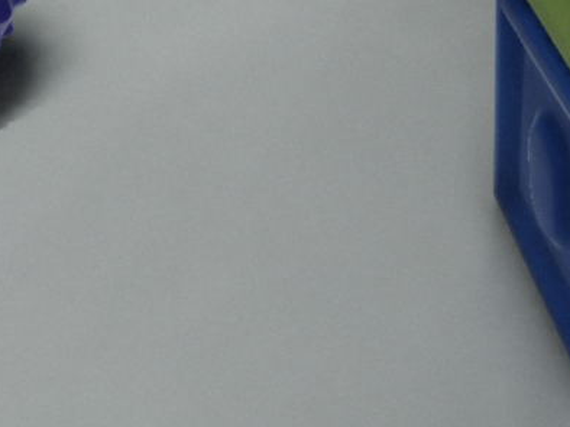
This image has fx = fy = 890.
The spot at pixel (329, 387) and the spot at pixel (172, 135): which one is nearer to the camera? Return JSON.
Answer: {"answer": "spot at pixel (329, 387)"}
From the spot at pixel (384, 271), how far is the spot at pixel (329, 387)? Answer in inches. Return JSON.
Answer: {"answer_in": 1.2}
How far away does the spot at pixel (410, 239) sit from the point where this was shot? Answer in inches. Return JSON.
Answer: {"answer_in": 7.3}
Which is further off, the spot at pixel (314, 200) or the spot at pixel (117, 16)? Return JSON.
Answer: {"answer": "spot at pixel (117, 16)"}
